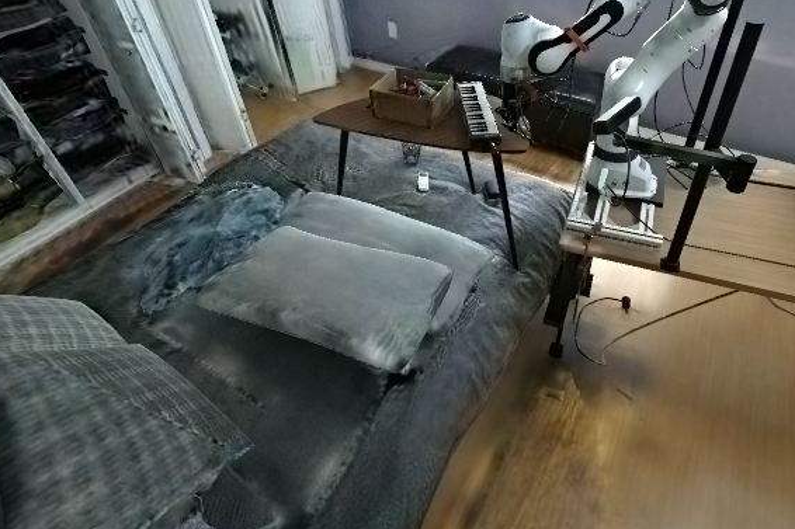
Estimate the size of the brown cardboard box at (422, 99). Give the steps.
Physical size ≈ 30.1 cm
Opposite edges: (369, 92), (453, 104)
Apparent size = √((453 - 369)² + (104 - 92)²) = 85 px
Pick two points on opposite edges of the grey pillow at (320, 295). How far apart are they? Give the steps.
Physical size ≈ 31.4 cm
Opposite edges: (306, 339), (339, 241)
Apparent size = √((339 - 306)² + (339 - 241)²) = 103 px
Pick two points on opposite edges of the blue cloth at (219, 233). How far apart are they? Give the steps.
Physical size ≈ 64.0 cm
Opposite edges: (139, 293), (276, 192)
Apparent size = √((276 - 139)² + (293 - 192)²) = 170 px
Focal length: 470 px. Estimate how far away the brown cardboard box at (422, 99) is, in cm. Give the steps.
Distance = focal length · physical size / apparent size = 470 · 30.1 / 85 = 166.4 cm
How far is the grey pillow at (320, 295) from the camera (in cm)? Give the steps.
Distance = focal length · physical size / apparent size = 470 · 31.4 / 103 = 143.3 cm
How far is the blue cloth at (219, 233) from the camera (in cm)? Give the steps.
Distance = focal length · physical size / apparent size = 470 · 64.0 / 170 = 176.9 cm
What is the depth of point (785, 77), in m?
2.53
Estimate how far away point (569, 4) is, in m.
2.96
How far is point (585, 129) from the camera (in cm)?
286.1
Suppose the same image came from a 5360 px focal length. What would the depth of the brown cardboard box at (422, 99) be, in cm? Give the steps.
Distance = focal length · physical size / apparent size = 5360 · 30.1 / 85 = 1898.1 cm
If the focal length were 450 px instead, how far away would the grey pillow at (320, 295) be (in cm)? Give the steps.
Distance = focal length · physical size / apparent size = 450 · 31.4 / 103 = 137.2 cm
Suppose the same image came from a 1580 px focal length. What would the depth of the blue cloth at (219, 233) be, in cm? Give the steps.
Distance = focal length · physical size / apparent size = 1580 · 64.0 / 170 = 594.8 cm
